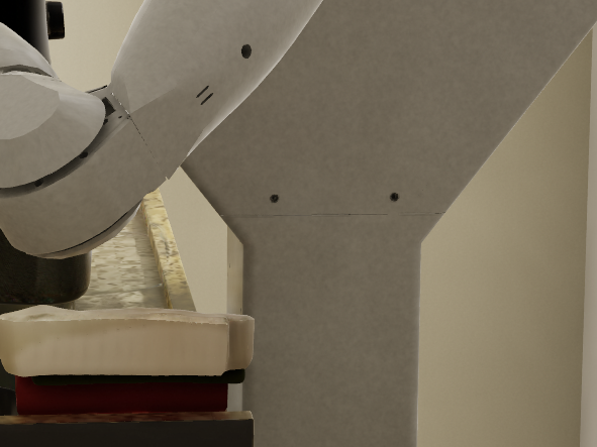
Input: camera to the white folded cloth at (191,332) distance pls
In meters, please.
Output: About 2.30 m
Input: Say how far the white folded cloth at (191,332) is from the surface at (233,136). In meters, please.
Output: About 0.51 m
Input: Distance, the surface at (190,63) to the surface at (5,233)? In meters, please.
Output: About 0.18 m
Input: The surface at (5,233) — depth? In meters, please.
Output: About 2.38 m
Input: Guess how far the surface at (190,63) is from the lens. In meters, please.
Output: About 2.38 m
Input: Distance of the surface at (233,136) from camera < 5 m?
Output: Yes
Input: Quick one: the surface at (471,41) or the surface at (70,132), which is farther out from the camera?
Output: The surface at (471,41)
